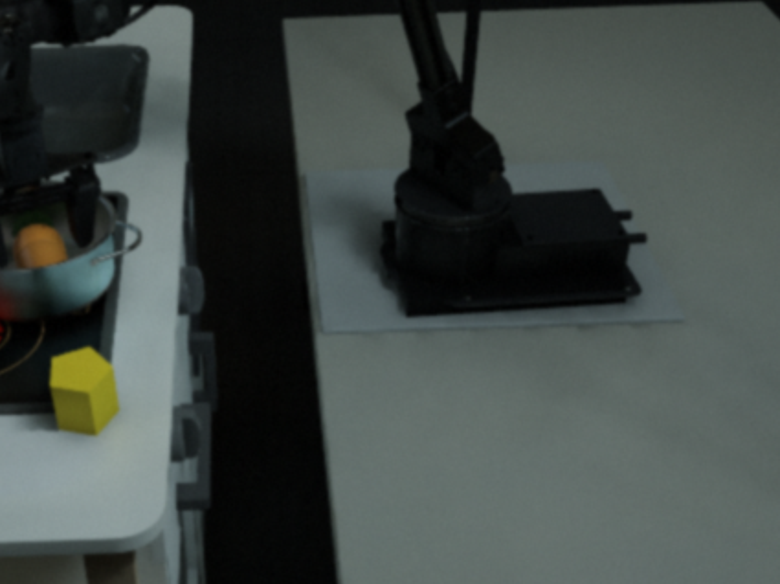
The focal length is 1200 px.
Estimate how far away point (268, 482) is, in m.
1.516
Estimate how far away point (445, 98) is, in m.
0.970
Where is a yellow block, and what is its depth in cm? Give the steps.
Position in the image: (87, 386)
Edges: (77, 351), (91, 434)
Span in the image = sqrt((91 - 77)**2 + (434 - 351)**2) = 84 px
Actual span ~ 5.3 cm
Depth = focal length * actual span / span in the image = 1200 * 5.3 / 84 = 75.7 cm
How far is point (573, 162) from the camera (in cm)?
125.2
